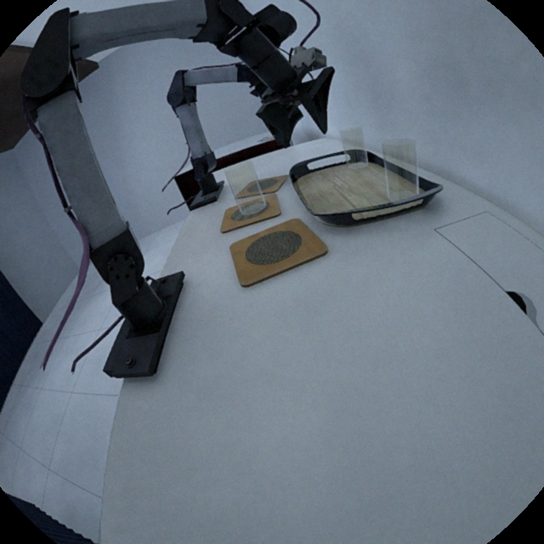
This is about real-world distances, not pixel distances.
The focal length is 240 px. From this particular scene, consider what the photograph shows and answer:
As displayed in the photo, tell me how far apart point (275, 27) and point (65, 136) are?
0.337m

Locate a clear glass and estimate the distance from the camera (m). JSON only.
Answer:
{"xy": [244, 190], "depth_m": 0.515}

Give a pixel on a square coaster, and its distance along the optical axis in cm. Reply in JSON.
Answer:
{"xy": [272, 256], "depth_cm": 38.8}

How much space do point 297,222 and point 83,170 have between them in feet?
1.220

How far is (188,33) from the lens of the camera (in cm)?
20.1

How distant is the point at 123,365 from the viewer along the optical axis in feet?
0.869

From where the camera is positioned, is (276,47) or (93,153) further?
(276,47)

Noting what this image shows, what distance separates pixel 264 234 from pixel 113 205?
283mm

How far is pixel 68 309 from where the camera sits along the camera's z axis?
0.558ft

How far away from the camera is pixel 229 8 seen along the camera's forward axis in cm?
17.8

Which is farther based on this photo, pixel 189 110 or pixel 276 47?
pixel 189 110

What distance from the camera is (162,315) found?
321 mm

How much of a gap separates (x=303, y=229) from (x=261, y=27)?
369 mm

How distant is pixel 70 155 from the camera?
0.180 m

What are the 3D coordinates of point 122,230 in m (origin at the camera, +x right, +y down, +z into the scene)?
(-0.181, -0.050, 0.248)

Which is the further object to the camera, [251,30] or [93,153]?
[251,30]

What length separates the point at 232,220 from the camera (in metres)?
0.564

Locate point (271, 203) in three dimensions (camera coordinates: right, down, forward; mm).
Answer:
(-1, -169, 575)

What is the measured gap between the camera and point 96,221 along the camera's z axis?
225 millimetres
